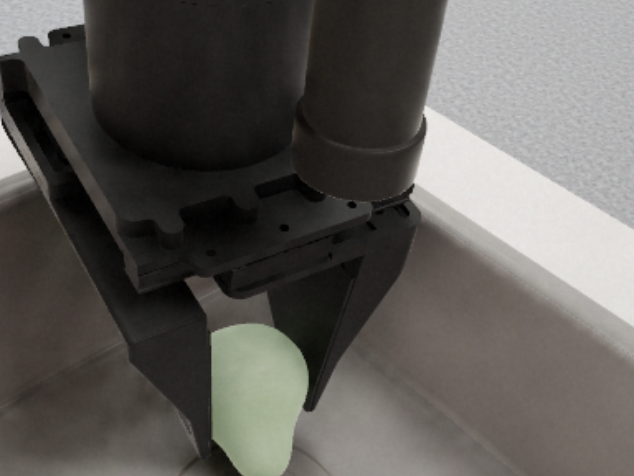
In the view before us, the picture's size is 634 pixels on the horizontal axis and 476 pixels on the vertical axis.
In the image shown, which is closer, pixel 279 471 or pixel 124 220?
pixel 124 220

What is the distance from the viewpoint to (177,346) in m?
0.20

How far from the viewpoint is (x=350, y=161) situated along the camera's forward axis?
155mm

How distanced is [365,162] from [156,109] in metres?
0.06

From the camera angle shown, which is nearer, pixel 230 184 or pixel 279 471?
pixel 230 184

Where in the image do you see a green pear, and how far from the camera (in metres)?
[255, 402], 0.245 metres

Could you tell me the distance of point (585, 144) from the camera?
1523 millimetres

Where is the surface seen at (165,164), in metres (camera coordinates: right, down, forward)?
(-0.037, -0.018, 0.201)

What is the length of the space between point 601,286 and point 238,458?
4.96 inches

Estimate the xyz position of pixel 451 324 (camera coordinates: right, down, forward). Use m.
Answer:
(0.045, 0.029, 0.277)

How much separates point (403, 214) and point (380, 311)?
79 millimetres

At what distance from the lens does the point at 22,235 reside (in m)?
0.26

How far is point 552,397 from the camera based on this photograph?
255mm

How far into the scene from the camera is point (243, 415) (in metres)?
0.24

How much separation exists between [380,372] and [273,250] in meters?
0.12

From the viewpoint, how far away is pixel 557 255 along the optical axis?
0.27 meters

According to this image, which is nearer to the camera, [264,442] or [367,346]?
[264,442]

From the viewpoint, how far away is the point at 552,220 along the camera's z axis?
283 mm
